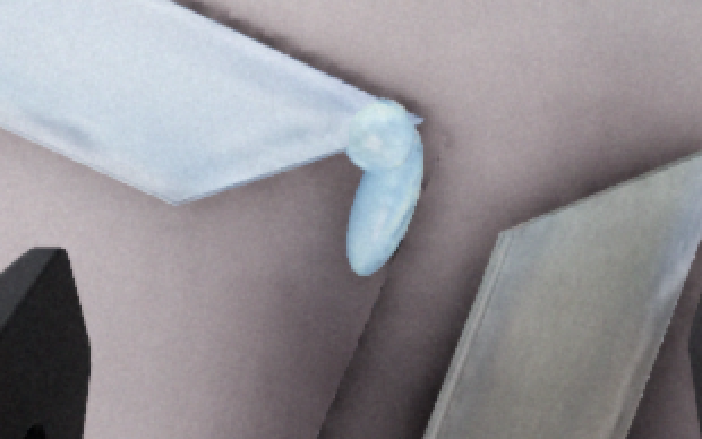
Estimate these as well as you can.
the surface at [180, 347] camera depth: 7.0 in
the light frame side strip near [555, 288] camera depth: 7.0 in
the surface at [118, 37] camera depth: 6.6 in
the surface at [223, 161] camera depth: 6.6 in
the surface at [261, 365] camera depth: 7.0 in
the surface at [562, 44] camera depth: 7.4 in
